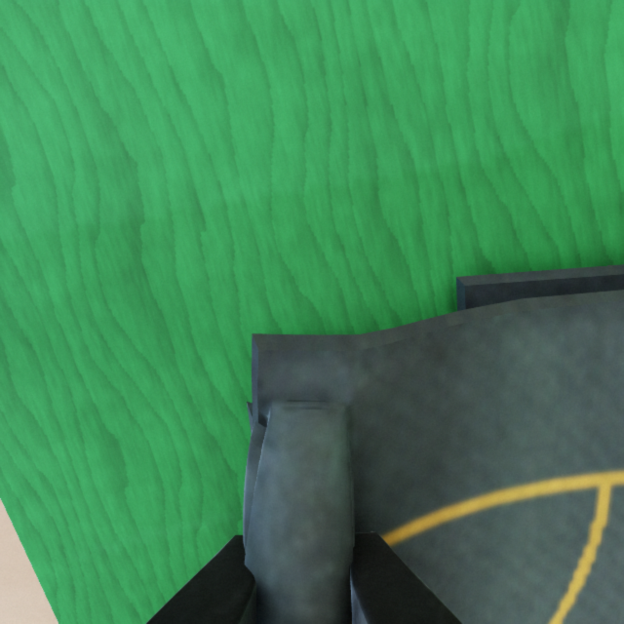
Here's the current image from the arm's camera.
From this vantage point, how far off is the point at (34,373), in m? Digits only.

0.128

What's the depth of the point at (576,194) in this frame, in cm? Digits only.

10.9

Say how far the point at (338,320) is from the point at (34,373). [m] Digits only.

0.063

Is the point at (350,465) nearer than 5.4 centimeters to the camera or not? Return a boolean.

False

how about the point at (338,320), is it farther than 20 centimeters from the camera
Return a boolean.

False

